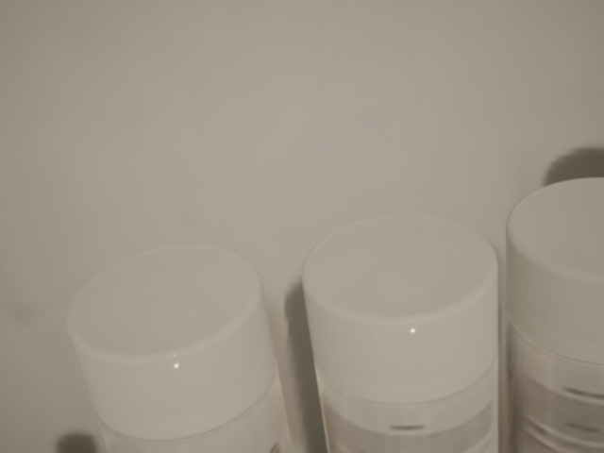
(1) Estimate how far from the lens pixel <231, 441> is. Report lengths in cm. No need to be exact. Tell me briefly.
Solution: Its depth is about 20 cm.
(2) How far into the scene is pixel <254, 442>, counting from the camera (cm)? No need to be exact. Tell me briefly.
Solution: Close to 20 cm.
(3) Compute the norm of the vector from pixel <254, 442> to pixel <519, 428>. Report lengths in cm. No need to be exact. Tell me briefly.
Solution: Around 7 cm, point to point.
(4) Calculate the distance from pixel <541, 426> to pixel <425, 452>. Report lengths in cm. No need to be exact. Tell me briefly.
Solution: About 4 cm, straight-line.
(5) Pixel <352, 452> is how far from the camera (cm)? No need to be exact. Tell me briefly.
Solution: Approximately 21 cm.
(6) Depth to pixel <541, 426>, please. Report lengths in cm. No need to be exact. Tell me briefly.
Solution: Approximately 21 cm.
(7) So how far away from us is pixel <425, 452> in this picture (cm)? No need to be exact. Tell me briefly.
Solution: Approximately 20 cm.
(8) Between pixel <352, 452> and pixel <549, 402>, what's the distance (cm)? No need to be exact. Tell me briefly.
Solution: That's roughly 5 cm.
